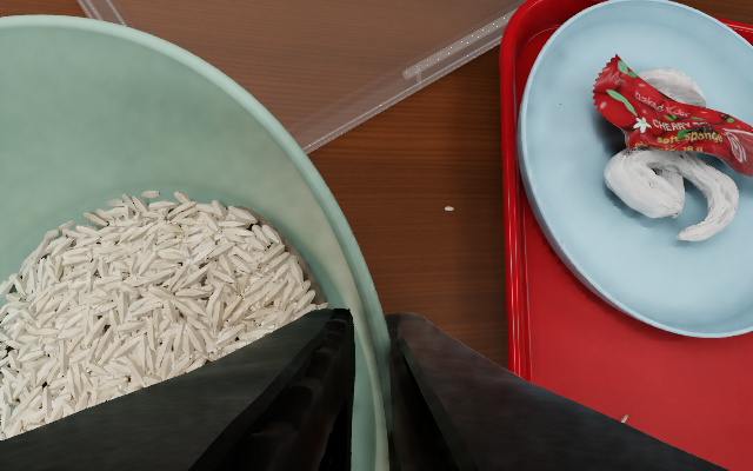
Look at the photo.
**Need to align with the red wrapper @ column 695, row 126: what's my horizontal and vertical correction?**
right: 16.2cm, up: 0.1cm

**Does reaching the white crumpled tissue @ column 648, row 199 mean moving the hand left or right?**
right

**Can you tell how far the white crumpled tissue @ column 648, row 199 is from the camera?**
25.8cm

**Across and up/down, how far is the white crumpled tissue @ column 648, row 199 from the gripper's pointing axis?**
right: 13.6cm, down: 3.2cm

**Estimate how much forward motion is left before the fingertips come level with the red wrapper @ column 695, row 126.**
20.2cm

